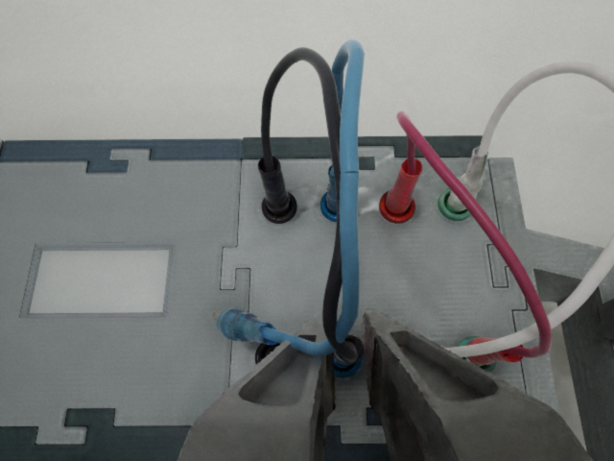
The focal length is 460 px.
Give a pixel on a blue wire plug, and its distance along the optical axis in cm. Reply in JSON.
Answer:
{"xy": [239, 319], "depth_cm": 13.0}

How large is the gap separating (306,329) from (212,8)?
288mm

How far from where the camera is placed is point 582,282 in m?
0.092

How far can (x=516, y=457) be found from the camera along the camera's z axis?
0.068 m

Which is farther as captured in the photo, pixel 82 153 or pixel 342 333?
pixel 82 153

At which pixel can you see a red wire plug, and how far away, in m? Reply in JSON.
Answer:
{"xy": [401, 201], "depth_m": 0.166}

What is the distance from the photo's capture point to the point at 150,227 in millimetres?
178

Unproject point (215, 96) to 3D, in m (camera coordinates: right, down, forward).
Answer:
(-0.060, -0.088, 0.304)

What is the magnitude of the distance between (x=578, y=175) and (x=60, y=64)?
34.4 centimetres

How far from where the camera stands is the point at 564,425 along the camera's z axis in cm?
7.3

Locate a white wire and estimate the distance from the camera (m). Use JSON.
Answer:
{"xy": [607, 81], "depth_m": 0.095}

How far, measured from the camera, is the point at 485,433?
7.2cm

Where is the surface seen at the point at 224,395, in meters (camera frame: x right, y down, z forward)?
(-0.015, 0.030, 0.085)

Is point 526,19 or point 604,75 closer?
point 604,75

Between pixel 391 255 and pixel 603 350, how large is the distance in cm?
8.2

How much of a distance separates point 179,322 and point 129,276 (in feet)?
0.090

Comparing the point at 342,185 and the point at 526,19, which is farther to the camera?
the point at 526,19

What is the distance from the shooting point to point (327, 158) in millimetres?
188

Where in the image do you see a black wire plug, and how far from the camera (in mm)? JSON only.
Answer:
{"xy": [273, 202], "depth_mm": 166}

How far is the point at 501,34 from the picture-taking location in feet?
1.043

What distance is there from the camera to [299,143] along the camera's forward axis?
7.49 inches
